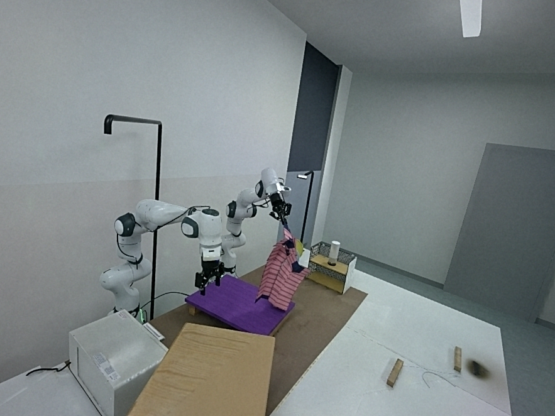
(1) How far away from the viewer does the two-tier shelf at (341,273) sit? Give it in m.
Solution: 1.94 metres
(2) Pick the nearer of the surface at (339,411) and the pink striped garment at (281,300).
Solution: the surface at (339,411)
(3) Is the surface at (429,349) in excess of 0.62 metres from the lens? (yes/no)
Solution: yes
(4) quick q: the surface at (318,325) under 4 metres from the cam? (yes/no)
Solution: yes
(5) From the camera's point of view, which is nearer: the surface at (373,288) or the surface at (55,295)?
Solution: the surface at (55,295)
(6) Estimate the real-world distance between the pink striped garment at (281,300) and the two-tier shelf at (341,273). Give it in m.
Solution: 0.64 metres
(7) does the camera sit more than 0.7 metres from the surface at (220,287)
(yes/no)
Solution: yes
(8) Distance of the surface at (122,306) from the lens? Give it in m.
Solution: 1.47 metres
